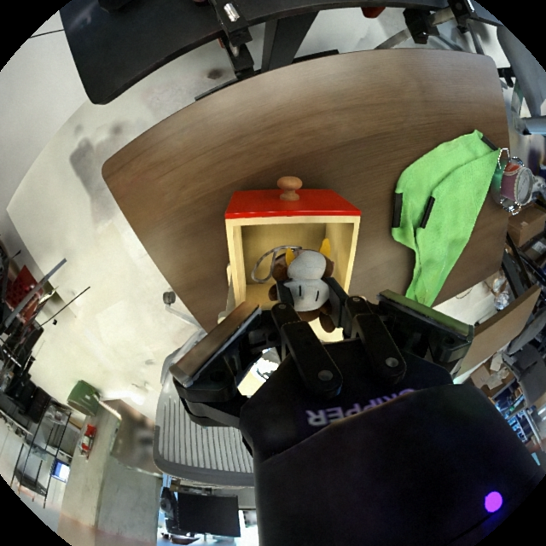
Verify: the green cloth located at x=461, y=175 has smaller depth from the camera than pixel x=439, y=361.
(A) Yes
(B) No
(B)

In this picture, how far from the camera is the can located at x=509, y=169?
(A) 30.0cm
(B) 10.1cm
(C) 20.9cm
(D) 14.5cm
(C)

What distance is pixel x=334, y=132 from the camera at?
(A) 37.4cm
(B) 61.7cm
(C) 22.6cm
(C)

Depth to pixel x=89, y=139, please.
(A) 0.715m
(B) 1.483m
(A)

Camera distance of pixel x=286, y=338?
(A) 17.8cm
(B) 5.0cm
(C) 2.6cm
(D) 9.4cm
(D)

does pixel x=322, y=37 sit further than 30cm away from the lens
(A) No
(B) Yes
(B)

